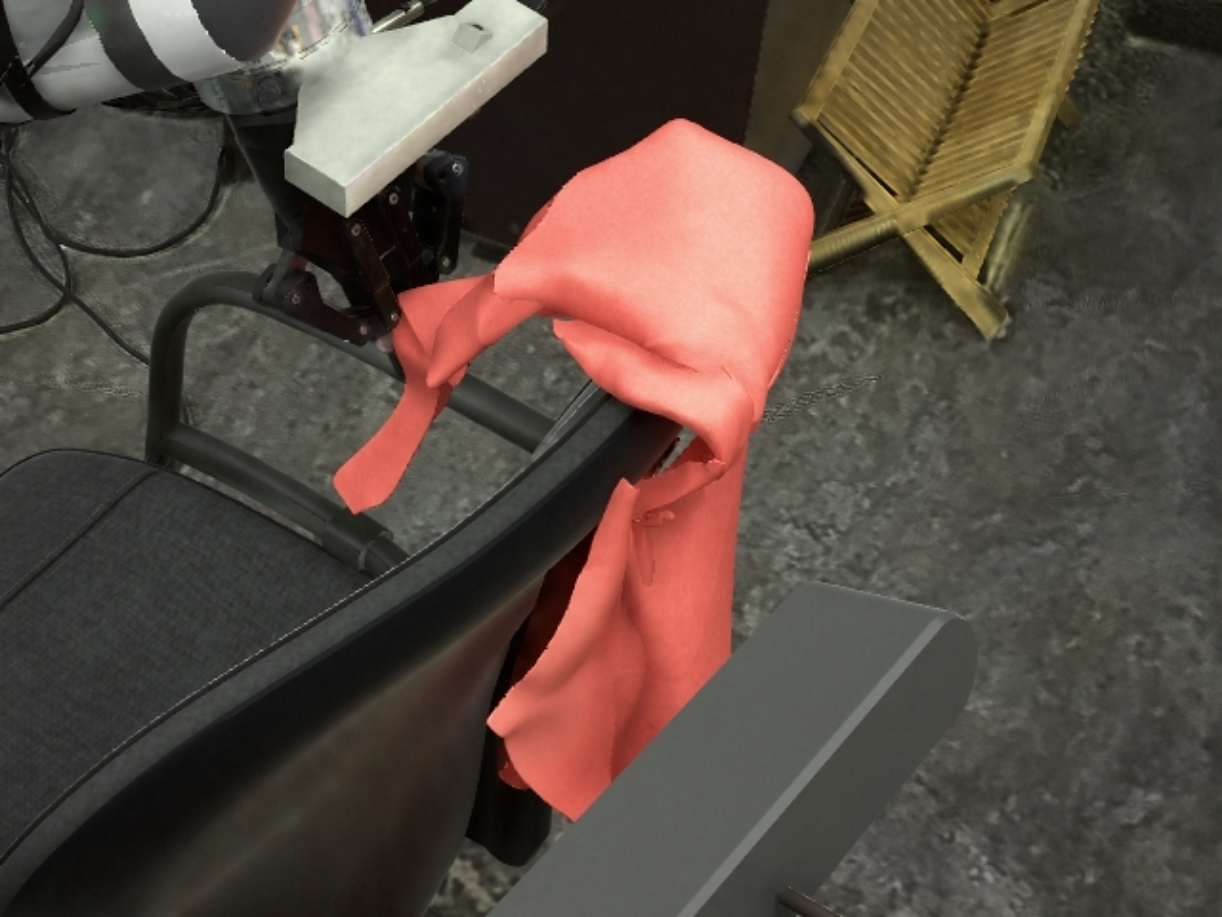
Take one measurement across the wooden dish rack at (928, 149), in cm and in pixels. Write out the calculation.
Physical size ≈ 26.6 cm
Edges: (807, 88), (1036, 167)
Size in pixels = sqrt((1036 - 807)^2 + (167 - 88)^2) = 242 px
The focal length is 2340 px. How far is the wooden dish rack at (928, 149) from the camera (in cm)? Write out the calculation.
Depth = focal length * physical size / size in pixels = 2340 * 26.6 / 242 = 257.2 cm
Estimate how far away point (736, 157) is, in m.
1.107
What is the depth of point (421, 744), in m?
1.250
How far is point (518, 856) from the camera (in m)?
1.539
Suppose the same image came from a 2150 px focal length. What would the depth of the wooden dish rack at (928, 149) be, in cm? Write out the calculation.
Depth = focal length * physical size / size in pixels = 2150 * 26.6 / 242 = 236.3 cm
